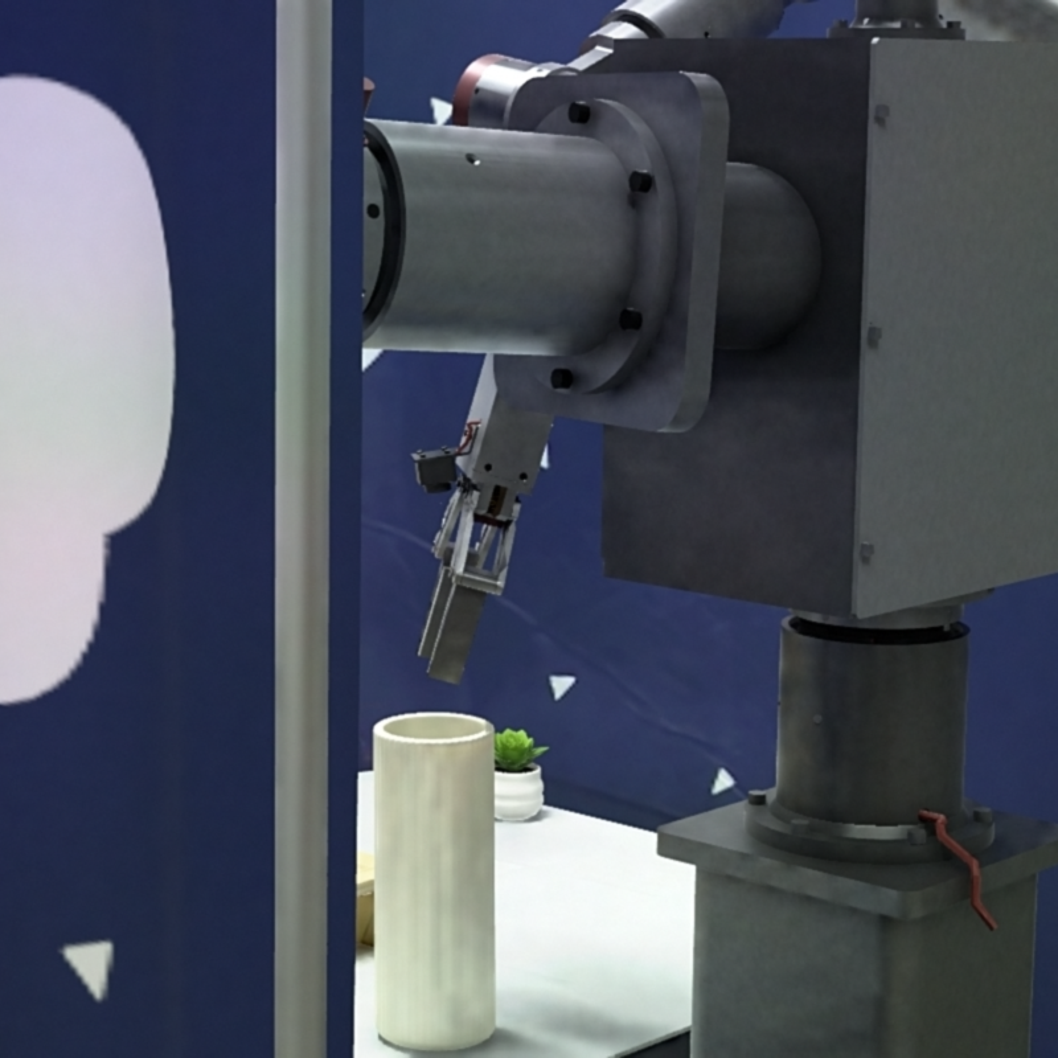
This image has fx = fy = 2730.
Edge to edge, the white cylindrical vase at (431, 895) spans 0.08 m.
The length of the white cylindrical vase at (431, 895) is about 0.21 m.
